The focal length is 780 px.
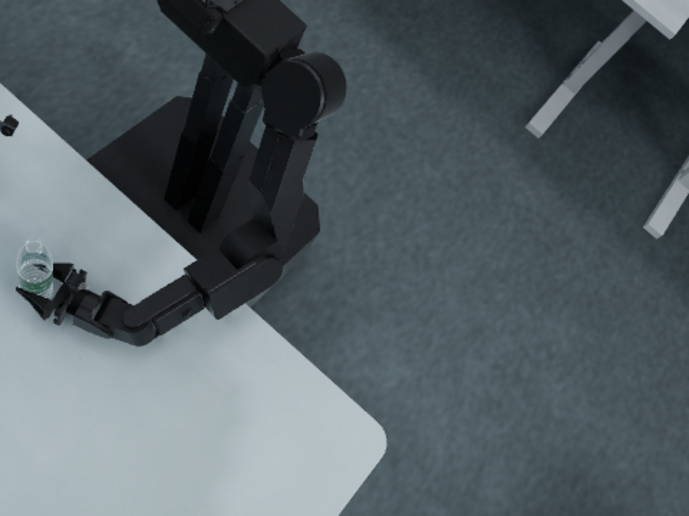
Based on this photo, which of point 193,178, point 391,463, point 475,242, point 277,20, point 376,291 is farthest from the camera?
point 475,242

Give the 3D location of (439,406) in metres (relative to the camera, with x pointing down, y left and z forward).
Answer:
(0.471, -0.302, 2.481)

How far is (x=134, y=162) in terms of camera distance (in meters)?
2.20

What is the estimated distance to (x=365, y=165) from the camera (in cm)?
277.3

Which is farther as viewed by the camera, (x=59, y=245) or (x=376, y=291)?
(x=376, y=291)

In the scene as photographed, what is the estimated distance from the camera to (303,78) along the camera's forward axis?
4.277ft

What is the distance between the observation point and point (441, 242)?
2.74m

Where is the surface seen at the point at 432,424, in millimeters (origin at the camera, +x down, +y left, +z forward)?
(523, -276, 2446)

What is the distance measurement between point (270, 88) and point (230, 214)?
941 mm

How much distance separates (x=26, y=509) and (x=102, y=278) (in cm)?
46.0

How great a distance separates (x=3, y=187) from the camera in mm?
1558

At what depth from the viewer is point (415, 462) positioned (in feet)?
7.80

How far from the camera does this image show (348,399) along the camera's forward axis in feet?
5.32

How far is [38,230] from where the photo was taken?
1.55 m

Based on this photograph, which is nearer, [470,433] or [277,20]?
[277,20]

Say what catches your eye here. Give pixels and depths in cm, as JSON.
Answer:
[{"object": "clear water bottle", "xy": [35, 280], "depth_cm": 136.9}]

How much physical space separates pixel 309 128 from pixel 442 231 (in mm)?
1465

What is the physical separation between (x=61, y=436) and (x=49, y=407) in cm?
5.8
